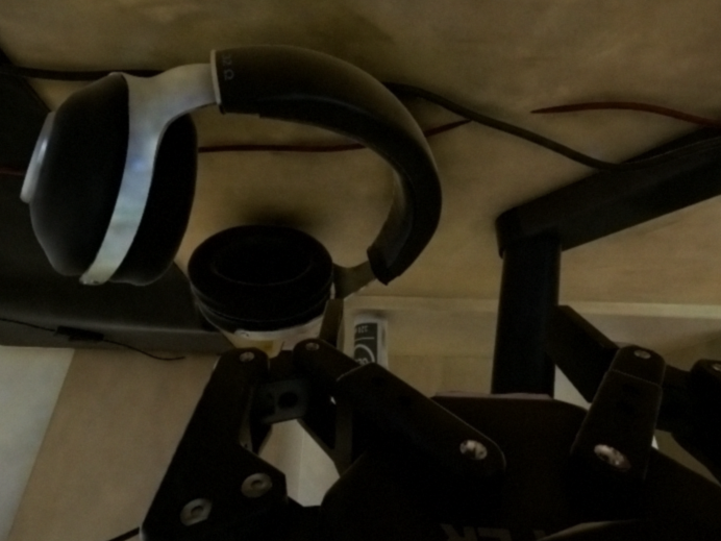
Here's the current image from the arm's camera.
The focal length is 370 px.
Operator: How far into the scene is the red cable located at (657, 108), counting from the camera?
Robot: 193 mm
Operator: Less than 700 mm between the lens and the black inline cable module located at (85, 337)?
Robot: Yes
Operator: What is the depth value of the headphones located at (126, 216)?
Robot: 155 mm
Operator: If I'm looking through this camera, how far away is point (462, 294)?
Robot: 444 mm
